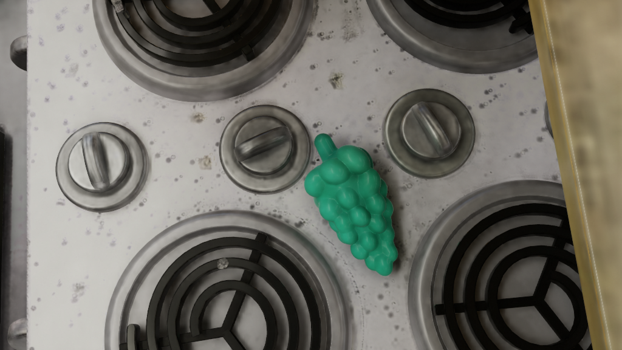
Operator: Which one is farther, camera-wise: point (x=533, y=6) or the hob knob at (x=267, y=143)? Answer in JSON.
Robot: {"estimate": "hob knob at (x=267, y=143)"}
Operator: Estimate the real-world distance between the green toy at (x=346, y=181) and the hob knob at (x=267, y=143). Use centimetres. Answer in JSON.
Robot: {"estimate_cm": 5.2}
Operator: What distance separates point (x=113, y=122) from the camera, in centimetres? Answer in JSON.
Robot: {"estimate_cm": 40.9}
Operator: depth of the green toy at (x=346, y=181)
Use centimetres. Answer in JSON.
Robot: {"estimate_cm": 36.1}
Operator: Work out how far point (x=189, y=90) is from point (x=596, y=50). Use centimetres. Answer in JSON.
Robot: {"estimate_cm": 28.5}
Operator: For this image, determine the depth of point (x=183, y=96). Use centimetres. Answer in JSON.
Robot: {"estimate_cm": 40.5}
